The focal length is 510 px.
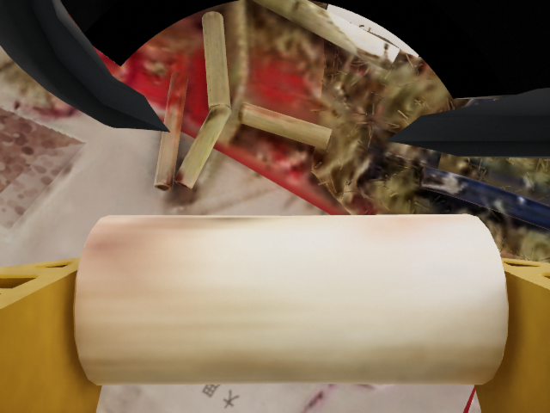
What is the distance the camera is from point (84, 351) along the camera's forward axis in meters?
0.08

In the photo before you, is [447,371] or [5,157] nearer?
[447,371]

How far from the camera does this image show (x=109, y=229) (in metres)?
0.08

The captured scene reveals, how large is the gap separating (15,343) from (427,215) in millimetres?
68

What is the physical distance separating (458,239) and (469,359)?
0.02 metres

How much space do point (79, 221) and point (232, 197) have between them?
99 millimetres

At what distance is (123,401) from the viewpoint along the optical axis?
295mm

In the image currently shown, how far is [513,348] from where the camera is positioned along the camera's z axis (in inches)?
3.10

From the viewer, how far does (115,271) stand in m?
0.08

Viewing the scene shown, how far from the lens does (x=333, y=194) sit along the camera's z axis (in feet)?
1.06

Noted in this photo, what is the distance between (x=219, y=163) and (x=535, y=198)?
20.5 centimetres

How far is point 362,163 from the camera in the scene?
0.33 metres

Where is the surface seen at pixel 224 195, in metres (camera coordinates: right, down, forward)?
(-0.033, -0.007, 0.329)

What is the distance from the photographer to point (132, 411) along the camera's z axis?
293 millimetres

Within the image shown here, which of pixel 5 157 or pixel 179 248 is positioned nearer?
pixel 179 248

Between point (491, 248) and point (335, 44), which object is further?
point (335, 44)

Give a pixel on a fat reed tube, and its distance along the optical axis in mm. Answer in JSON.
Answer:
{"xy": [436, 326], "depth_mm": 77}

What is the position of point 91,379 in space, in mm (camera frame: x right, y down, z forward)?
(-30, 28, 82)
